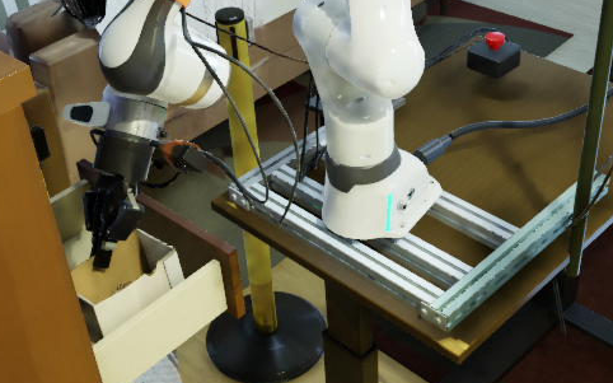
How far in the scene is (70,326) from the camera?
104.4 centimetres

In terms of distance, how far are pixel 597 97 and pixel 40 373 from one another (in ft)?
2.861

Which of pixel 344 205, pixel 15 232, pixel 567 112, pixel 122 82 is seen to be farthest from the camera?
pixel 567 112

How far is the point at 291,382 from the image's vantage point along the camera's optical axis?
8.083 ft

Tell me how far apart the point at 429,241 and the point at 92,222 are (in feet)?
2.039

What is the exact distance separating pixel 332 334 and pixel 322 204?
26.1 cm

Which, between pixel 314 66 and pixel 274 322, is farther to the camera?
pixel 274 322

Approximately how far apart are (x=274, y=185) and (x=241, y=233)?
1.252m

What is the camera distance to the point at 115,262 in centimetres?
125.7

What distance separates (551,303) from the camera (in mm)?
2373

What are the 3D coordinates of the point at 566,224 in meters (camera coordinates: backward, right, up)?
(-1.553, 0.445, -0.057)

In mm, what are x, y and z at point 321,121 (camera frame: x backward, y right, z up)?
(-1952, 31, 150)

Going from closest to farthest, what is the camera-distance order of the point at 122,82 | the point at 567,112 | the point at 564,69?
the point at 122,82
the point at 567,112
the point at 564,69

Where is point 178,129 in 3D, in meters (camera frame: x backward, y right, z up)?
(-3.050, -0.429, 0.209)

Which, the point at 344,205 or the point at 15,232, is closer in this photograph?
the point at 15,232

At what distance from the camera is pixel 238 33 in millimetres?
1960

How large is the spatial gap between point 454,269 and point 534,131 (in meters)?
0.482

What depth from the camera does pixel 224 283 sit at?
1276 millimetres

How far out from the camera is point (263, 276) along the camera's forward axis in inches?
94.59

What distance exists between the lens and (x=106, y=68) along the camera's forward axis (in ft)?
3.575

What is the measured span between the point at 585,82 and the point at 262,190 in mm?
788

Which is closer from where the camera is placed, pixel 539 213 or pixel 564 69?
pixel 539 213

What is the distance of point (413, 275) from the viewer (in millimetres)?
1478
